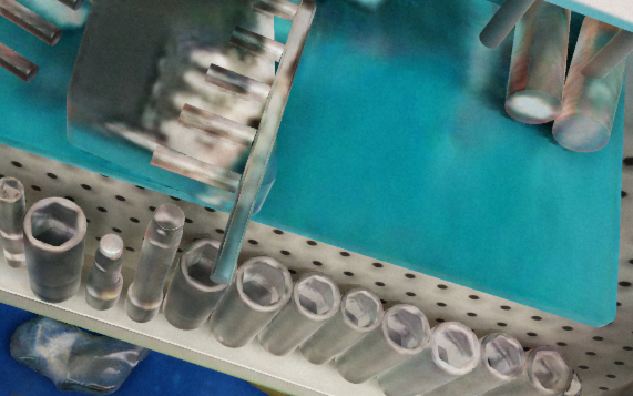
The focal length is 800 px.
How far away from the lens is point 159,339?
0.40 meters

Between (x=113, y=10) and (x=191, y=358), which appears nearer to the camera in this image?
(x=113, y=10)

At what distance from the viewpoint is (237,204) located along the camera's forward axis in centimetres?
13.2

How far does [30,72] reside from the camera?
0.437 ft

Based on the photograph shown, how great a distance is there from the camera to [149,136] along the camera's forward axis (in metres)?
0.14

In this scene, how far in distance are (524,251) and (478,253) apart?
1.1 cm

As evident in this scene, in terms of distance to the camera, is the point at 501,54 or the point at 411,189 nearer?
the point at 411,189

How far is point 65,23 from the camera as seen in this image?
16.1cm

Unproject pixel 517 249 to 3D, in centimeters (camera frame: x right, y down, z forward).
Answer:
(4.1, 1.1, 16.7)

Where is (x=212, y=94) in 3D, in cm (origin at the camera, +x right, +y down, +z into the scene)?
(-1.9, -1.9, 14.5)

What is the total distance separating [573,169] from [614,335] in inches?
7.86

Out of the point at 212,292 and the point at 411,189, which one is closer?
the point at 411,189

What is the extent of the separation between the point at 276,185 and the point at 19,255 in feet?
0.86

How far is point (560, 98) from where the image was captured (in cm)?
17.2

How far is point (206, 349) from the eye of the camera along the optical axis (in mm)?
407

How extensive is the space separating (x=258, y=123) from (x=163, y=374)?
431mm

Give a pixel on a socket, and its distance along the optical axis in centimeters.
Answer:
(61, 224), 35.7 centimeters

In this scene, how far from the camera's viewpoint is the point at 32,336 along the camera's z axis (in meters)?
0.52
